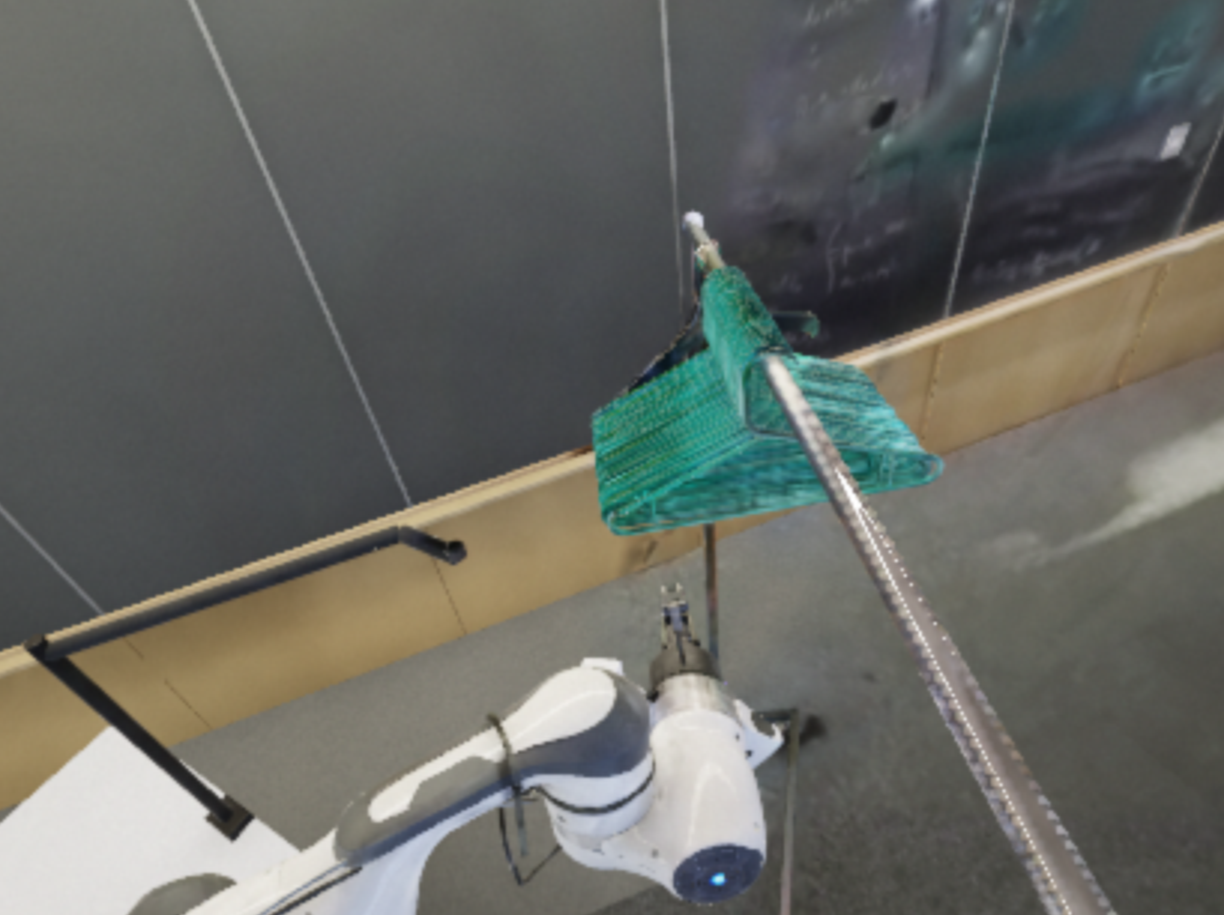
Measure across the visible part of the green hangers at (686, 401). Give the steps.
Real span ≈ 31.4 cm
Endpoints: (601, 504), (763, 308)
Span in the image = √((763 - 601)² + (504 - 308)²) = 254 px
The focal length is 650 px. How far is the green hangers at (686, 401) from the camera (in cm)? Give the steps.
Distance = focal length × real span / span in the image = 650 × 31.4 / 254 = 80.4 cm
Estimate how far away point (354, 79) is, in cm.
148.7
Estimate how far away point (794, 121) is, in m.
1.83
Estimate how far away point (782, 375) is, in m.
0.67
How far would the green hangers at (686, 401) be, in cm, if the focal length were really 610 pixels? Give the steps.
Distance = focal length × real span / span in the image = 610 × 31.4 / 254 = 75.4 cm
